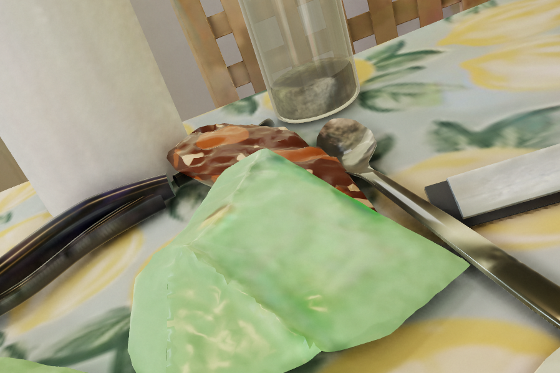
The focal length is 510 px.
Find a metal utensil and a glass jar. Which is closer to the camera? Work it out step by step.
Metal utensil: at (345, 146), depth ≈ 25.0 cm
Glass jar: at (302, 71), depth ≈ 27.7 cm
Depths: 25.0 < 27.7
Closer to the camera: metal utensil
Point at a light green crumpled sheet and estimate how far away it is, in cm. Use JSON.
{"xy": [256, 276], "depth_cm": 15.6}
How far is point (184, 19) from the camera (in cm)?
63.2
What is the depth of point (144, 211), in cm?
26.5
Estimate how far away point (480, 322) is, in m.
0.14
